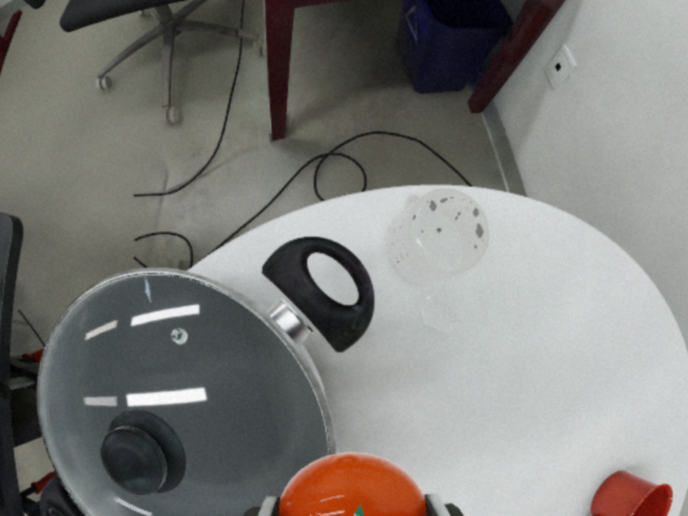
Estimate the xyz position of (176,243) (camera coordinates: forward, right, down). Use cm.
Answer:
(109.2, -54.4, -4.6)

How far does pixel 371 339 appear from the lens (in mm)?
336

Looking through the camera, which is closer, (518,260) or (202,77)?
(518,260)

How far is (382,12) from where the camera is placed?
125.5cm

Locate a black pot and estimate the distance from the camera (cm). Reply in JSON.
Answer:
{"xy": [304, 290], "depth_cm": 23.2}

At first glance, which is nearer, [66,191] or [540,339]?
[540,339]

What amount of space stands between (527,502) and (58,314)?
57.51 inches

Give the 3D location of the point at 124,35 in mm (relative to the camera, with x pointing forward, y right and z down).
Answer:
(1207, -990, -1008)

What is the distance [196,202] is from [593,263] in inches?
43.41

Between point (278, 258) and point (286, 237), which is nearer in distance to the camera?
point (278, 258)

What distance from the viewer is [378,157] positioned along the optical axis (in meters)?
1.158

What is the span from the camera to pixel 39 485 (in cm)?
32.9

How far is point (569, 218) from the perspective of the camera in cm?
36.2

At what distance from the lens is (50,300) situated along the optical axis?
1041mm

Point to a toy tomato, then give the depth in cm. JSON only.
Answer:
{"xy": [367, 510], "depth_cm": 10.4}

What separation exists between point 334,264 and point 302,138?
917mm

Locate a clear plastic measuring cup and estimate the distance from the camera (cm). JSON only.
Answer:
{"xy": [446, 230], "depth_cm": 26.5}

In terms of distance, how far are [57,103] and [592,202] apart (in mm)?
2015

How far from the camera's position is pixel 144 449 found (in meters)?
0.166

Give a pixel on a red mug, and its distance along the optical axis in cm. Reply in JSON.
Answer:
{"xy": [621, 499], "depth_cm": 26.7}

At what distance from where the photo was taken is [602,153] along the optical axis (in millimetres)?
674
